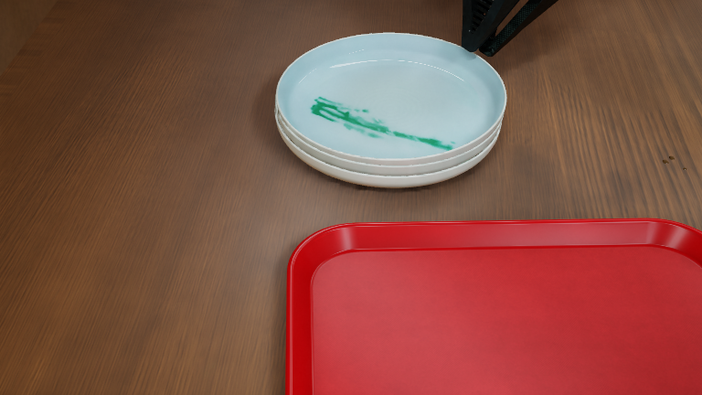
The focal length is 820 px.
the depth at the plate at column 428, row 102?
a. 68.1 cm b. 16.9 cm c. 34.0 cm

a.

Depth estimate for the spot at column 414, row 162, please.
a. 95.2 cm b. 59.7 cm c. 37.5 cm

b.

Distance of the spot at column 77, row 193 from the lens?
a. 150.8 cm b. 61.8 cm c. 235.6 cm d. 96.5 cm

b.

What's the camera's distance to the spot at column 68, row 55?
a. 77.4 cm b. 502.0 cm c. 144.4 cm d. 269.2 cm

a.

